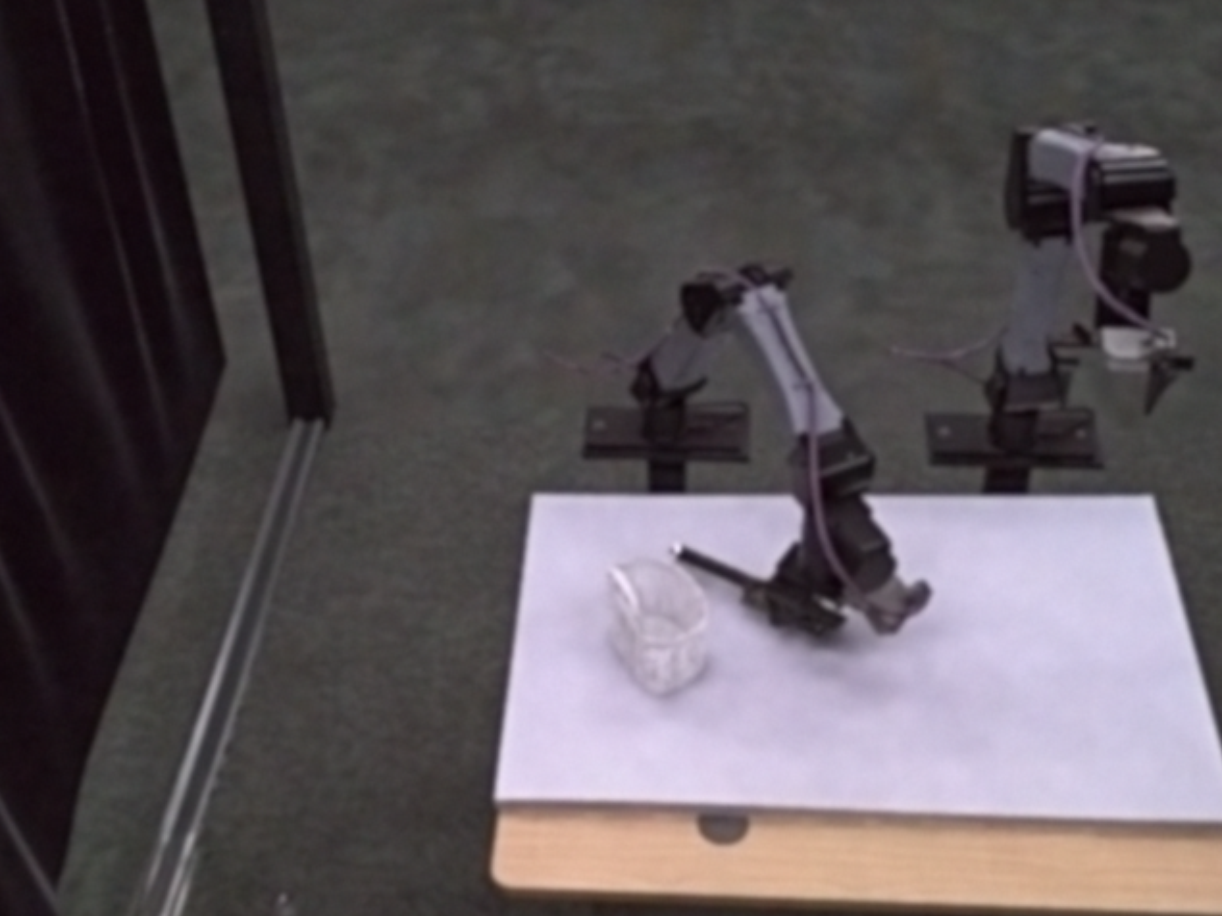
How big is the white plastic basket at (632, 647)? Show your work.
Real size ≈ 15.6 cm
Opposite edges: (653, 558), (666, 690)
Apparent size = sqrt((666 - 653)^2 + (690 - 558)^2) = 133 px
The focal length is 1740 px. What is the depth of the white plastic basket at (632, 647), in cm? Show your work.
Depth = focal length * real size / apparent size = 1740 * 15.6 / 133 = 204.1 cm
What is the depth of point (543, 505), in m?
2.261
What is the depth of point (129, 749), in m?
2.785
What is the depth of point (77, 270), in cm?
267.2
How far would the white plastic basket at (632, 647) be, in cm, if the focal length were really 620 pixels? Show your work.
Depth = focal length * real size / apparent size = 620 * 15.6 / 133 = 72.7 cm
